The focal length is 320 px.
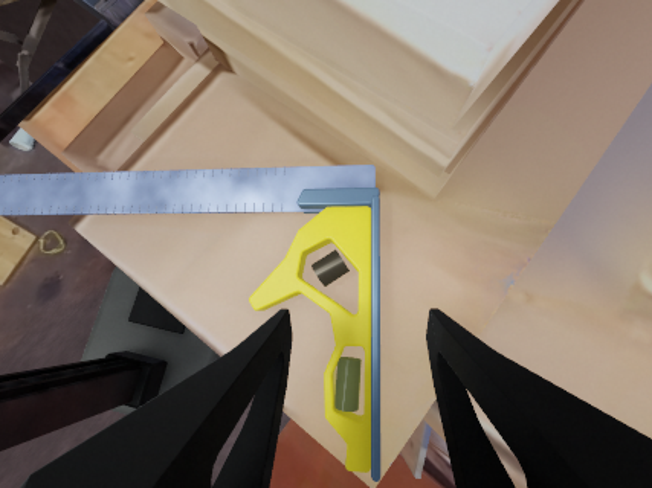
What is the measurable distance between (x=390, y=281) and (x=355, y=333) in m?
0.03

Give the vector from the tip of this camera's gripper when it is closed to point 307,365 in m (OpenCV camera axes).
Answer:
(-0.021, 0.031, 0.041)

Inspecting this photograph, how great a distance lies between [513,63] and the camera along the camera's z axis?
0.11m

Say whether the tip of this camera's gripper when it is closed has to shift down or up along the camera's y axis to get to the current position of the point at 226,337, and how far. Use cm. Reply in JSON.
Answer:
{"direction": "down", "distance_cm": 1.9}

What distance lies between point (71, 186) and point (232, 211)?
10.0 centimetres

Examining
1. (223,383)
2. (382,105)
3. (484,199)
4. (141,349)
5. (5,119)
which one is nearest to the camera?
(223,383)

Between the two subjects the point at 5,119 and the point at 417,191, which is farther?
the point at 5,119

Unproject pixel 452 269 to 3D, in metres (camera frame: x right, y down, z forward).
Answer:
(0.064, 0.013, 0.159)

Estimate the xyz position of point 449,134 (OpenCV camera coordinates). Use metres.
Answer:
(0.043, -0.038, 0.110)

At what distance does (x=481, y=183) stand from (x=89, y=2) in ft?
2.49

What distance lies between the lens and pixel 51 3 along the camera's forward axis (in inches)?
53.37

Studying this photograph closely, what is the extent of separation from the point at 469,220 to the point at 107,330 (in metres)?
1.27

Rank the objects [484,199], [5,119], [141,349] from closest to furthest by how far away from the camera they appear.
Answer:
[484,199] < [5,119] < [141,349]

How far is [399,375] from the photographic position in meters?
0.15

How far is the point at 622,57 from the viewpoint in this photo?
0.17 m

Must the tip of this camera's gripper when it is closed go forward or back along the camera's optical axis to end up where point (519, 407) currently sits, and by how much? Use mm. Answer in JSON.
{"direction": "back", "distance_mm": 60}

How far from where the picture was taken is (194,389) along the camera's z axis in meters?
0.06

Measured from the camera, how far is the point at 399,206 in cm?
16.9

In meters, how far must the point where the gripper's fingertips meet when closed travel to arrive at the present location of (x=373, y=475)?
0.07

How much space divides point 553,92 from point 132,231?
0.25 meters

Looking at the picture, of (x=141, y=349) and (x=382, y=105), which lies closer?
(x=382, y=105)

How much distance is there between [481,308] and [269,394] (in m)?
0.11

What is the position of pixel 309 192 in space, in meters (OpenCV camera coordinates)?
(-0.008, -0.025, 0.159)

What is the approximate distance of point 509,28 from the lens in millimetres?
77

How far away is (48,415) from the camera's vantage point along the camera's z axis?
2.284 ft

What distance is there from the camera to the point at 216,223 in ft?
0.58

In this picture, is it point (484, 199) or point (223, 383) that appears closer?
point (223, 383)
